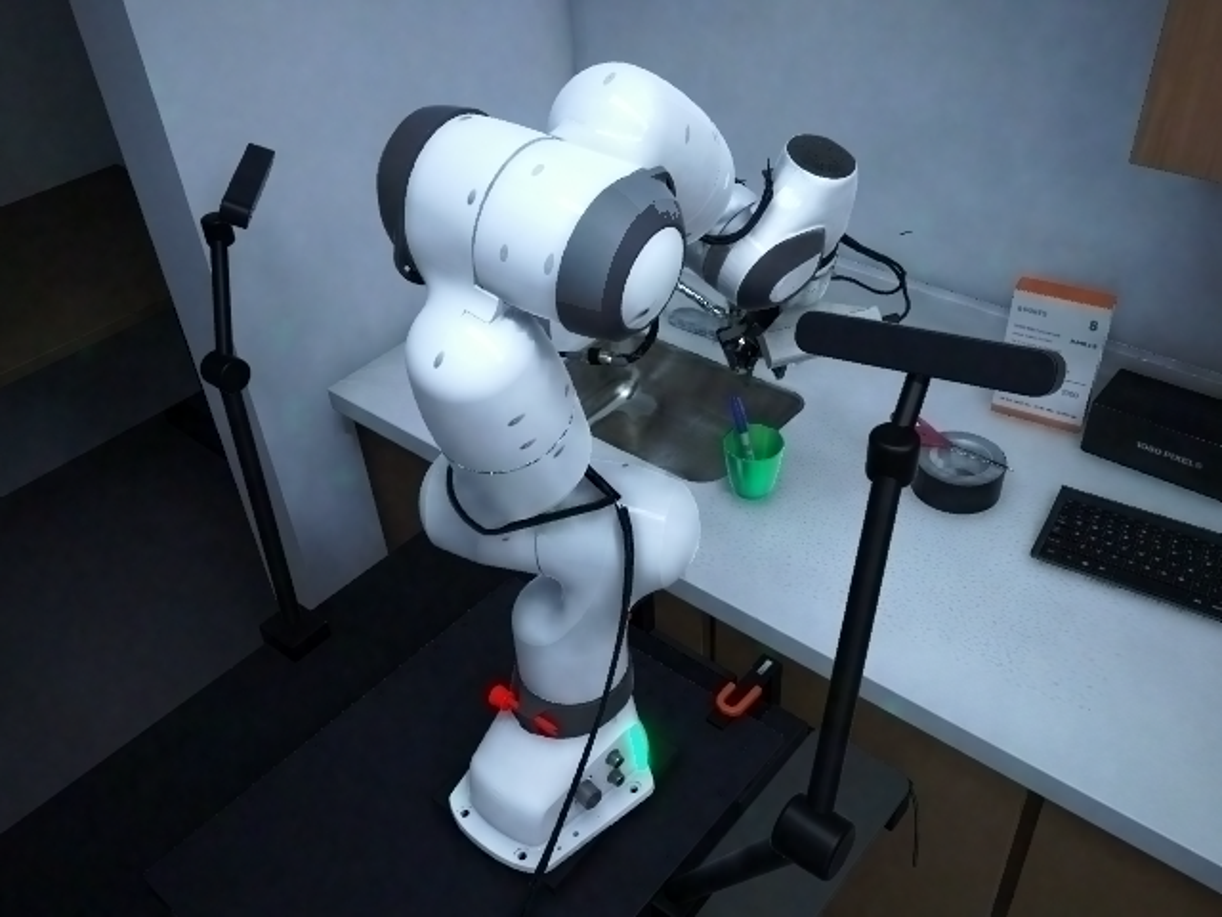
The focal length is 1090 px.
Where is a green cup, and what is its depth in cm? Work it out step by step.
Pixel: (764, 440)
Endpoints: (754, 424), (754, 500)
Size in the image = 500 - 424 = 76 px
True size ≈ 10.1 cm
Distance from the camera = focal length · true size / size in the image = 1090 · 10.1 / 76 = 144.9 cm
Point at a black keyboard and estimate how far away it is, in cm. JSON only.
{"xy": [1106, 556], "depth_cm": 130.0}
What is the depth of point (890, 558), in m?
1.334
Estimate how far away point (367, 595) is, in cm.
144.4
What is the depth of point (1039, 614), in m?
1.250
